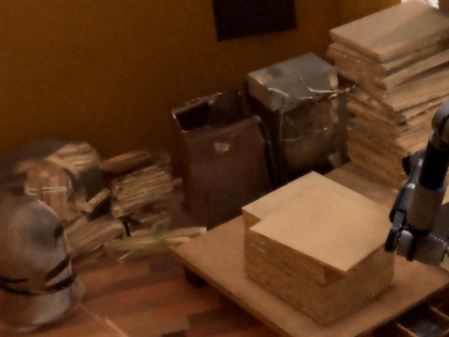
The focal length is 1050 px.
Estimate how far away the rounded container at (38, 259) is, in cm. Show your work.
True size ~ 36.6 cm
Edge pixels: (9, 198), (49, 321)
Size in the image = sqrt((49 - 9)**2 + (321 - 198)**2) = 129 px
Distance from the camera = focal length * true size / size in the image = 1050 * 36.6 / 129 = 297.9 cm
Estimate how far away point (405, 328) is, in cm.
268.8
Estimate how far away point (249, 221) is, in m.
2.753
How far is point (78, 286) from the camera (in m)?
3.104
